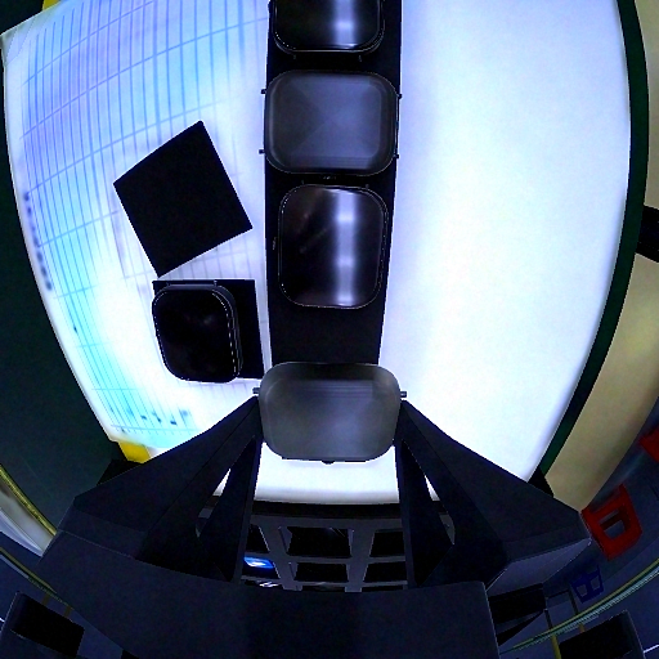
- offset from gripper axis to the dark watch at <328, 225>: Left: 1 mm; up: 60 mm
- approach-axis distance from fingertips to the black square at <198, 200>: 45 mm
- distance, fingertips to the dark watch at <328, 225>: 67 mm
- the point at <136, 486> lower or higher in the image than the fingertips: Lower
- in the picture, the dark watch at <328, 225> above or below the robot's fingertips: Above
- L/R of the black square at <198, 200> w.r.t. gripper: Left
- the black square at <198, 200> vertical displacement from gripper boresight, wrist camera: Up: 71 mm
